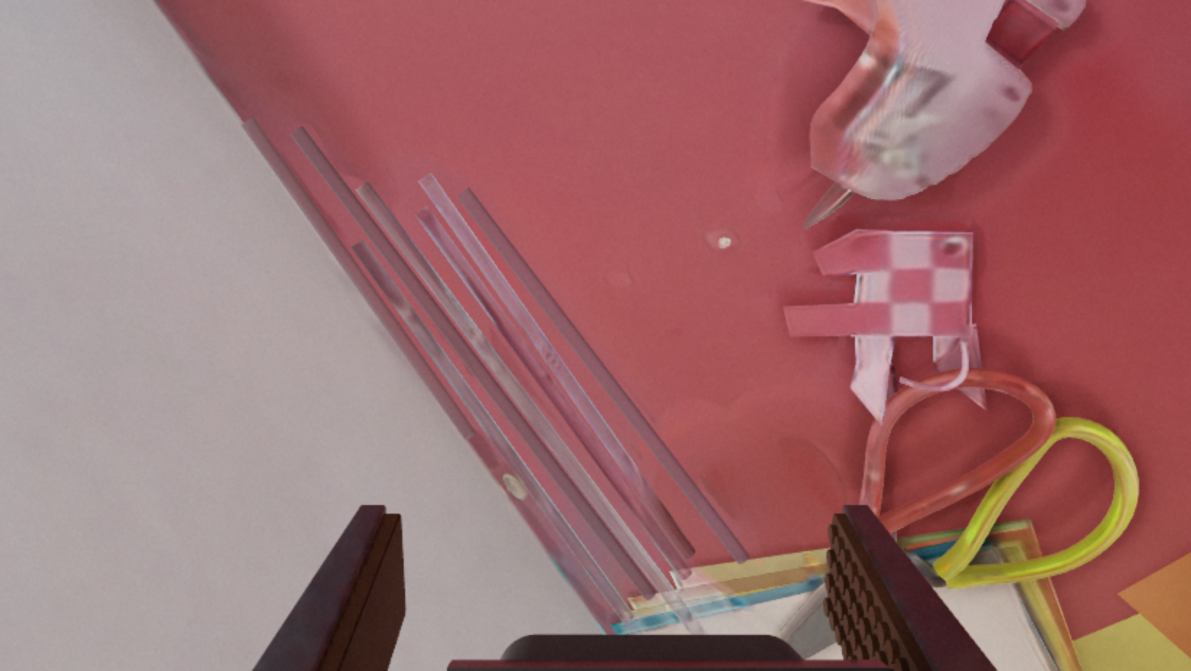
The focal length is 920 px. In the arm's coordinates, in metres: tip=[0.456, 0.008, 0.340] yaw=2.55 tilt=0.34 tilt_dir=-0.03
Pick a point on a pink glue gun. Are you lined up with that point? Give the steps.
Pink glue gun: pixel (968, 20)
Spot straight below the gripper: (758, 163)
Offset right in the image ≈ 0.071 m
Offset up in the image ≈ 0.066 m
Image right, in the arm's axes = (cos(yaw), sin(yaw)) = (cos(2.55), sin(2.55)) = (-0.830, 0.558)
Image up, in the arm's axes = (-sin(yaw), cos(yaw)) = (-0.558, -0.830)
Move = offset right × image right + offset up × image up = 0.071 × (-0.830, 0.558) + 0.066 × (-0.558, -0.830) = (-0.096, -0.015) m
Target = tip + move = (0.456, 0.008) + (-0.096, -0.015) = (0.360, -0.007) m
Distance to move = √((-0.096)² + (-0.015)²) = 0.097 m
Lined up (within 0.02 m)? 0.097 ≥ 0.02, so no
